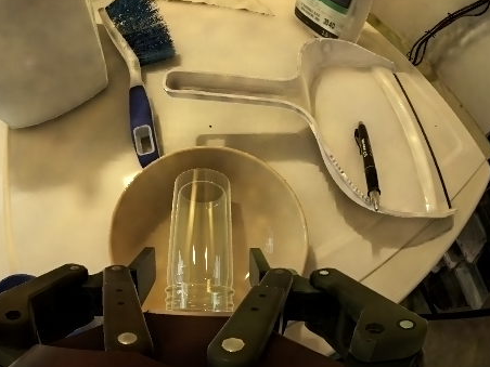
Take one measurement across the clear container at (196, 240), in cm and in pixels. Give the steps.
True span ≈ 4.2 cm
Endpoints: (169, 240), (231, 240)
Apparent span = 231 - 169 = 62 px
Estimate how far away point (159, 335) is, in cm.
6.3
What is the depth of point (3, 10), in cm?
14.9
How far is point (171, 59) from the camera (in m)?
0.337
